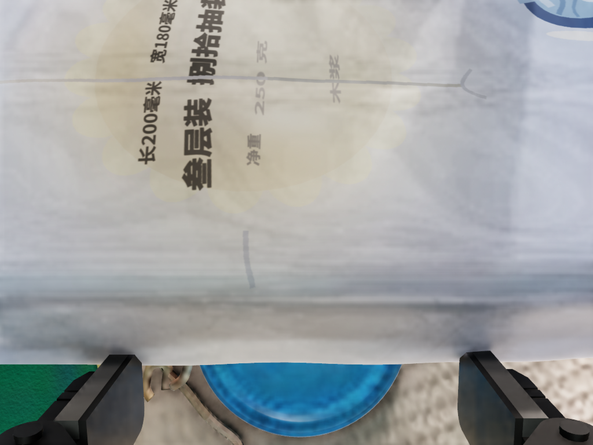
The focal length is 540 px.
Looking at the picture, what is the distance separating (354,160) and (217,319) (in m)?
0.045

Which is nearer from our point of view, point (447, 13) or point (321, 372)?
point (447, 13)

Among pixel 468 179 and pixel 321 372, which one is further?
pixel 321 372

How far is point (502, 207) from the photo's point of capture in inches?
4.47

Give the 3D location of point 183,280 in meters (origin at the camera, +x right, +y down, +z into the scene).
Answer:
(-0.022, 0.011, 0.105)

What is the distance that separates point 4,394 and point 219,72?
0.630ft

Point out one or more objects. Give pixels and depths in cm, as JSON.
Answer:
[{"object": "thin string", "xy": [220, 427], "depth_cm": 25.8}]

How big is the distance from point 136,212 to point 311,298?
0.039 m

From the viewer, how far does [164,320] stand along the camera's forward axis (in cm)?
11.7

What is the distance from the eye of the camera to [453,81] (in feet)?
0.425

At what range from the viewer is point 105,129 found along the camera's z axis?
11.8cm

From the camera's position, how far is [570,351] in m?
0.145

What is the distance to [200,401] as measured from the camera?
26.2 cm

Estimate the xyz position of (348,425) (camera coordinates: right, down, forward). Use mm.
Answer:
(25, 96, 257)

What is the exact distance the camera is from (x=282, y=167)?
4.51 inches

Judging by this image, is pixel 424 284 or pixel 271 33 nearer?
pixel 424 284

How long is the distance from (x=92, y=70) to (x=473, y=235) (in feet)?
0.305

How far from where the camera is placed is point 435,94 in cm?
12.7
